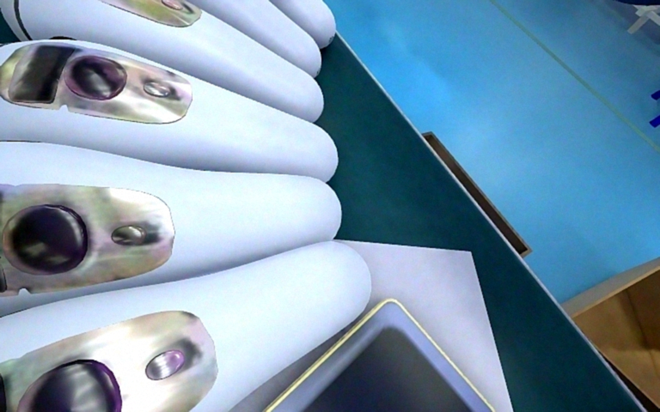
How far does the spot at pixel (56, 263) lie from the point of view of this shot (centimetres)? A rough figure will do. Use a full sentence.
The distance between the lens and the spot at pixel (56, 263) is 13 cm.
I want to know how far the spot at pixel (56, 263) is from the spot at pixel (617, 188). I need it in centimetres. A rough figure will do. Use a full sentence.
The straight-line distance between the spot at pixel (56, 263) and the spot at pixel (617, 188) is 200 cm.
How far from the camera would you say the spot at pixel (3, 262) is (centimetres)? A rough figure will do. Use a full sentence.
The estimated depth of the spot at pixel (3, 262) from the camera is 12 cm.
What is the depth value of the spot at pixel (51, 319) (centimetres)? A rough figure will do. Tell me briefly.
The depth of the spot at pixel (51, 319) is 11 cm.
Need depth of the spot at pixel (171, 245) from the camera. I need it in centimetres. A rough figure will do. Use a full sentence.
Seen from the camera, the spot at pixel (171, 245) lies at a depth of 15 cm.
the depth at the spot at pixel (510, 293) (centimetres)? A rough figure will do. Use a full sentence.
Seen from the camera, the spot at pixel (510, 293) lies at a depth of 23 cm.
